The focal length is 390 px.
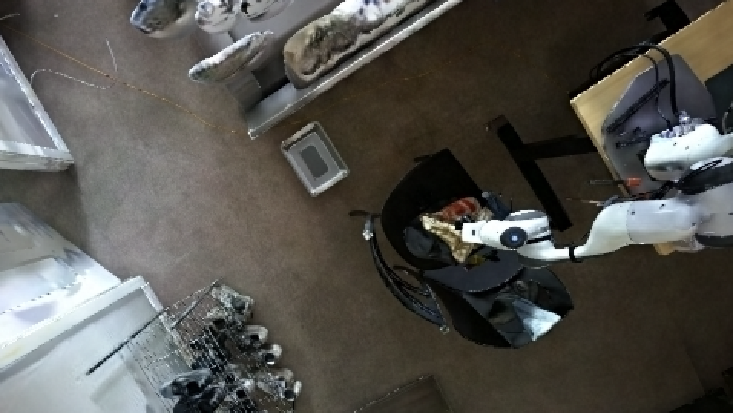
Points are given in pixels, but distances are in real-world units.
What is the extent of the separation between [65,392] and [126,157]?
135.9cm

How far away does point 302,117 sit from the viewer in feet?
7.218

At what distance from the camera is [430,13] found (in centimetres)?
147.9

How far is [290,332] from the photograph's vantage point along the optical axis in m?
2.241

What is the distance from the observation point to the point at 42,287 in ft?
4.953

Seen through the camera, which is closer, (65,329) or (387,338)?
(65,329)

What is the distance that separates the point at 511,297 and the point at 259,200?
4.506 ft

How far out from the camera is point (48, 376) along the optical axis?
1113mm

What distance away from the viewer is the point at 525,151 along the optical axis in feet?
7.096

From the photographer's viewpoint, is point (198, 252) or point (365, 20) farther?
point (198, 252)

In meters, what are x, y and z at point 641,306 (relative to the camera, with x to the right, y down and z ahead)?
(1.471, 0.593, 2.550)

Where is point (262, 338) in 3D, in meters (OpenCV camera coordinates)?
(-0.618, 0.774, 2.099)

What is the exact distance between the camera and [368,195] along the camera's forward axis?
7.475 ft

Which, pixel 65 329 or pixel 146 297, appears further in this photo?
pixel 146 297

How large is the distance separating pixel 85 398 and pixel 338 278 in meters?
1.416

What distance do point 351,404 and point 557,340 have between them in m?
1.251

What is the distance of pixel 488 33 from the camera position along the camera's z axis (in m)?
2.338
